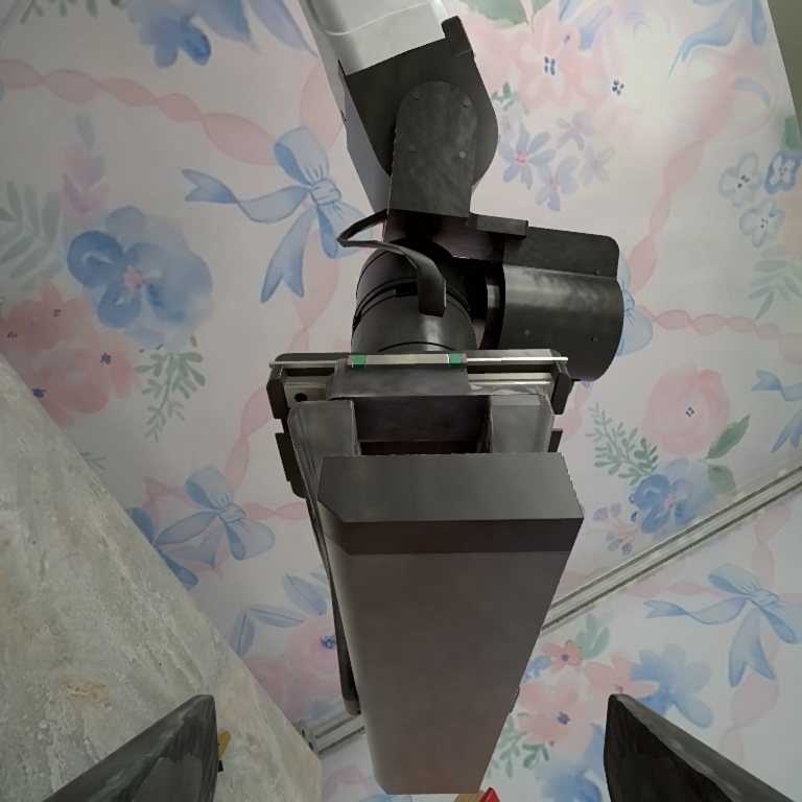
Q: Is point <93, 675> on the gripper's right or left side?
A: left
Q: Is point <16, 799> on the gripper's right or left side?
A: left
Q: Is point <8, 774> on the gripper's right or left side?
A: left
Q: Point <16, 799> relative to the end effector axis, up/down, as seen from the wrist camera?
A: down 22.4 centimetres
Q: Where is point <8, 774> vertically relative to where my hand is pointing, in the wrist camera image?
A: down 21.1 centimetres
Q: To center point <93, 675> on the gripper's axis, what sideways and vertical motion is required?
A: left 25.0 centimetres, then down 22.2 centimetres
